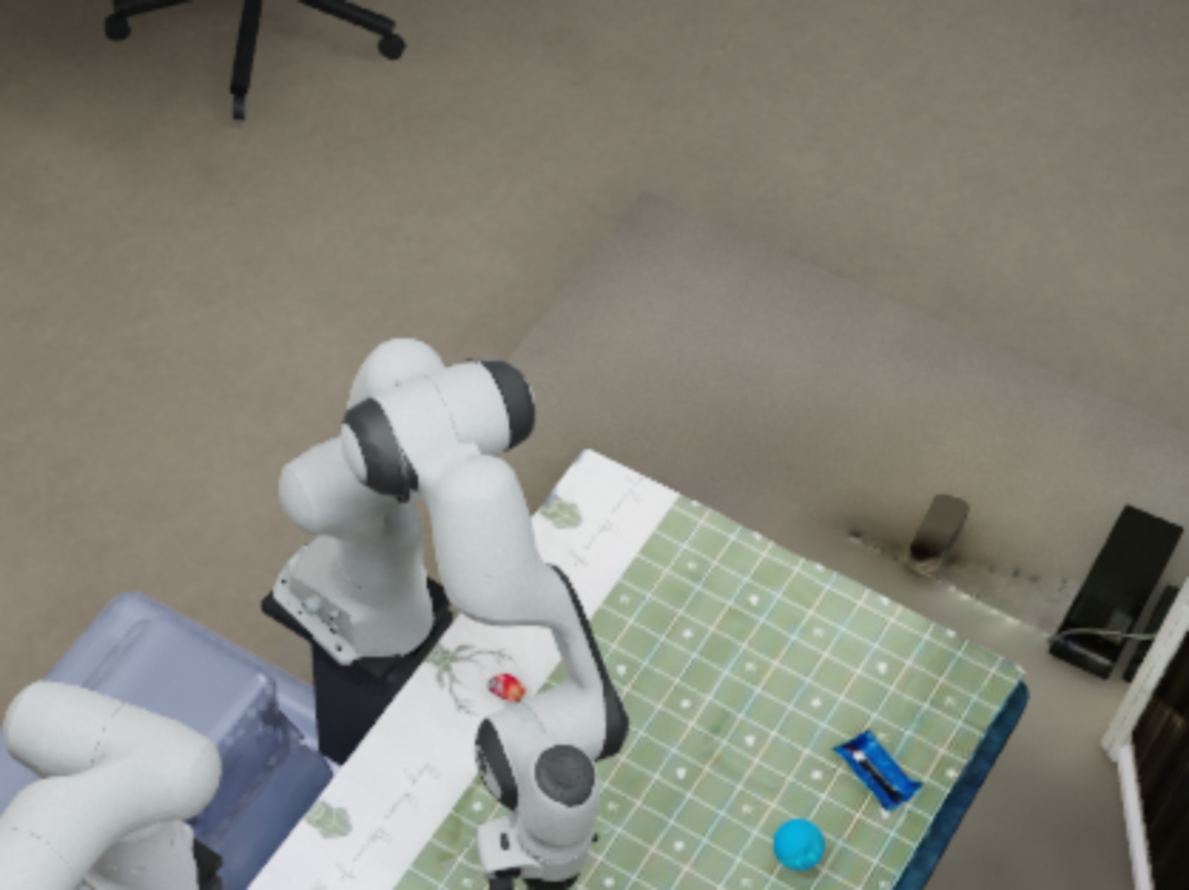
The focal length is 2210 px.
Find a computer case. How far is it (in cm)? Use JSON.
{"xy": [1110, 581], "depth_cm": 392.5}
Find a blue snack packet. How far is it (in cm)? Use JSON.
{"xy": [857, 749], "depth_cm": 290.5}
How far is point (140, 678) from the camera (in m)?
2.938
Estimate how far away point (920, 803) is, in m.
2.881
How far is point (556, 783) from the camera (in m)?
2.426
